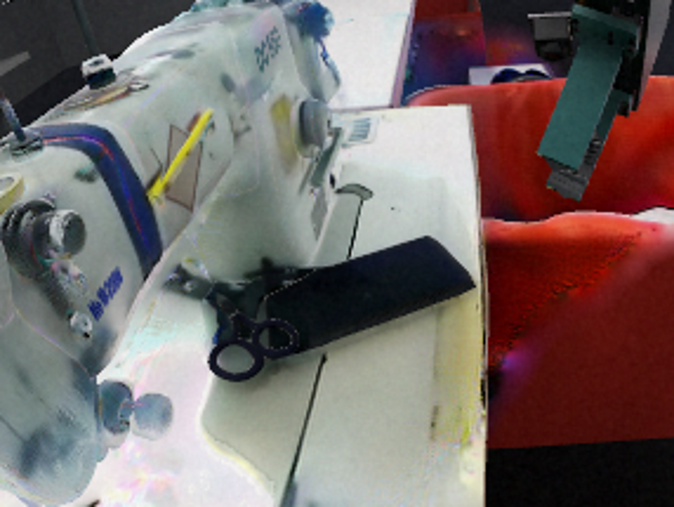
(1) Let me know the depth of the thin yellow stick at x=184, y=152. Tell me briefly.
Solution: The depth is 31.4 centimetres.
(2) Would you say the spot at x=592, y=463 or the white sewing machine at x=3, y=347 is farther from the camera? Tell me briefly.
Solution: The spot at x=592, y=463 is the farther one.
(3) Is the spot at x=15, y=371 farther from the camera than the scissors at x=286, y=326? Answer yes or no.
Solution: no
(4) Given 110 centimetres, is the black fabric pouch at x=342, y=298 nearer the camera than that? Answer yes or no.
Solution: yes
(5) What's the length of the vector from the scissors at x=286, y=326 to the thin yellow stick at x=184, y=152? Tell me briefly.
Solution: I'd say 18.2 centimetres.
(6) Give an estimate of the distance between the white sewing machine at x=3, y=347 and the black fabric pouch at x=342, y=298. Tell me briefly.
Solution: 31.3 centimetres
(7) How far is the spot at x=500, y=307 from me, looking through this camera? Tell me briefly.
Solution: It's about 62.8 centimetres away.
(8) For this image, is the camera closer to the spot at x=496, y=477 or not, when compared with the spot at x=29, y=446? Answer yes or no.
Solution: no
